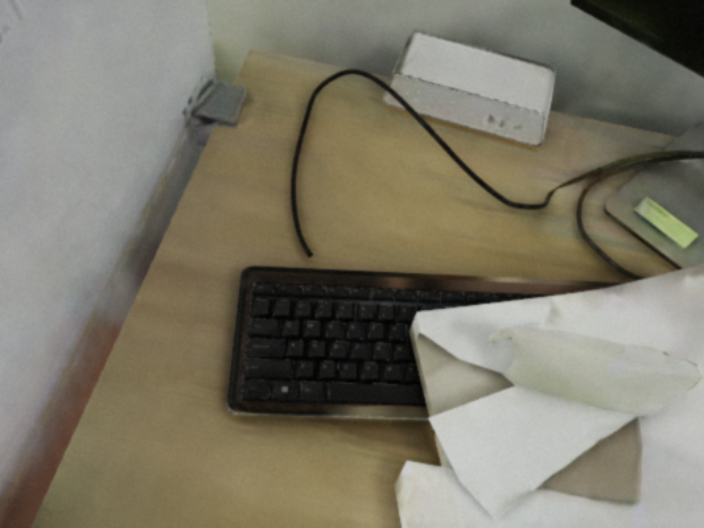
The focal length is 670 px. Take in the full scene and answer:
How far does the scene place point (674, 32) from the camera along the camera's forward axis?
0.59 meters

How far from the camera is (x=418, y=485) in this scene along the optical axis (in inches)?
20.56

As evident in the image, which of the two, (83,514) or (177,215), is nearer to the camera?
(83,514)

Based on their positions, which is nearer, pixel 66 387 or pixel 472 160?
pixel 66 387

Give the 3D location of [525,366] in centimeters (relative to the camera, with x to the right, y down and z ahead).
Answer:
(13.6, 8.0, 51.9)

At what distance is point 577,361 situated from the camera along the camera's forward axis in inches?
19.60

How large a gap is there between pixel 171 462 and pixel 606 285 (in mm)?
428

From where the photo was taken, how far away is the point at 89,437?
557 mm

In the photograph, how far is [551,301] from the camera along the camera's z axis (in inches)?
23.14

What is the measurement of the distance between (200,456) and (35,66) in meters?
0.32

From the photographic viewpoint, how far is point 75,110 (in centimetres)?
53.4

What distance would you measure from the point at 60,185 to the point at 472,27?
0.53 m

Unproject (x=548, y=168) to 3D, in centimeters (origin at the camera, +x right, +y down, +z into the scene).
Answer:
(22.5, -11.0, 75.6)

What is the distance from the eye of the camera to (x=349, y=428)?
574 millimetres

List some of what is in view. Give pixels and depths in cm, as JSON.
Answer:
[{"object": "small white box", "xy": [486, 75], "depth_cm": 74.7}, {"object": "black cable", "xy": [342, 73], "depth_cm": 74.7}, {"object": "yellow-green sticky note", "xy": [651, 214], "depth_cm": 71.1}]

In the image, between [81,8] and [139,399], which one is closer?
[81,8]

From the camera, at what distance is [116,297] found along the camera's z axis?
0.69 metres

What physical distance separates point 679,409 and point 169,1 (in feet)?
1.99
